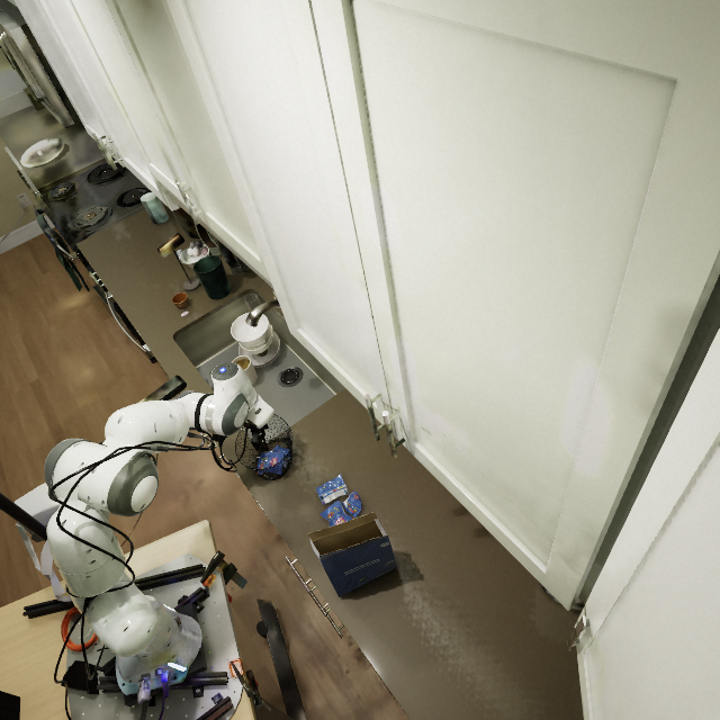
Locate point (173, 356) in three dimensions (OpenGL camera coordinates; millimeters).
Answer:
(-718, 15, -2121)

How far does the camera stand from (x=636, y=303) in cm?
43.3

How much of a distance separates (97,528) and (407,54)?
36.44 inches

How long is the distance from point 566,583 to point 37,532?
4.157 ft

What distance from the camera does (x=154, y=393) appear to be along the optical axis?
152.5 cm

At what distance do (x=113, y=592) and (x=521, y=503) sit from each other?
2.784 feet

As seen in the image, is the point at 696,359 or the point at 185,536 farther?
the point at 185,536

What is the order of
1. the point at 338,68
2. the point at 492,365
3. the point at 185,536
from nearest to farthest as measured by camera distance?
the point at 338,68
the point at 492,365
the point at 185,536

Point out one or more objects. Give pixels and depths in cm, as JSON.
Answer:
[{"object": "blue packet", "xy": [333, 487], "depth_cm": 163.5}, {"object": "cabinet door", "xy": [293, 185], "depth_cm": 90.3}, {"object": "blue snack box", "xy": [367, 558], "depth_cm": 134.7}]

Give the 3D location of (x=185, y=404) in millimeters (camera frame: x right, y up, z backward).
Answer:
(-438, -111, -1377)

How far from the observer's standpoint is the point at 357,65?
57.4 cm

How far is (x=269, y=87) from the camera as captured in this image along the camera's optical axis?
77.3cm

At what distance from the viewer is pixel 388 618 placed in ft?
4.53

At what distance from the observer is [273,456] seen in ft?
5.62

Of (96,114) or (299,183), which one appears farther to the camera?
(96,114)

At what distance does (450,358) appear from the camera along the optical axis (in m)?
0.78

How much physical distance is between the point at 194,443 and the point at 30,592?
987 mm

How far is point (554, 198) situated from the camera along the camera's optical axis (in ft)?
1.50
